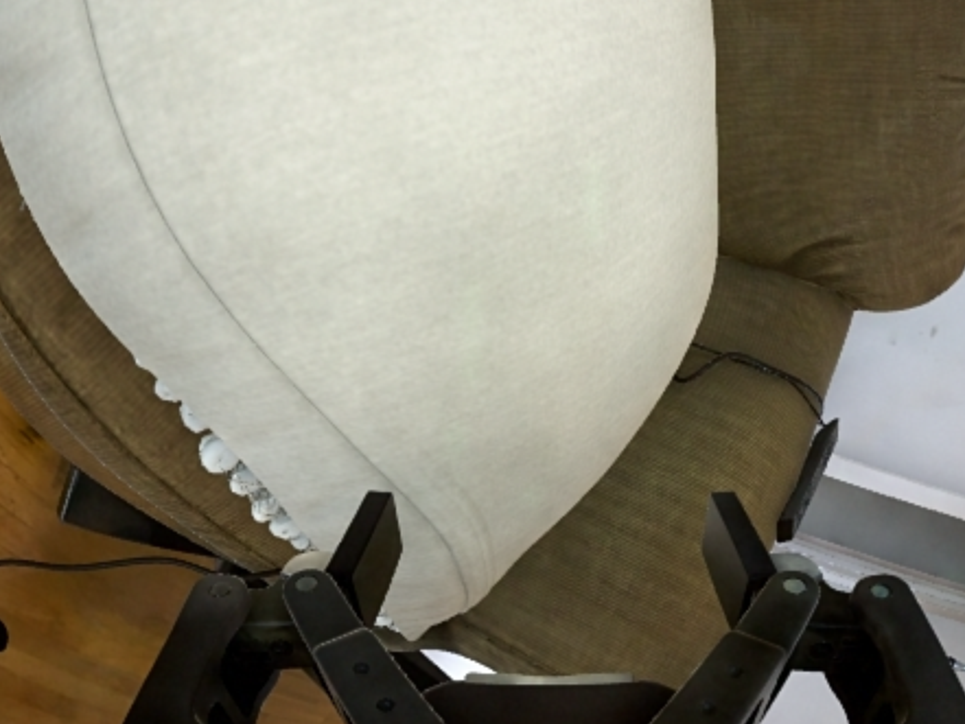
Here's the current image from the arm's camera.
Does point (x=405, y=486) appear on the left or right relative to the tool tip?
left

What lateral offset do the fingertips have to make up to be aligned with point (x=661, y=495)? (Unit: cm)
right: 10.0 cm

Is the gripper going to be short of point (x=397, y=622) even after moving 4.4 cm in the direction it points?
yes

How far should the end effector advance along its axis to be level with point (x=405, y=486)? (Unit: cm)
5.7 cm

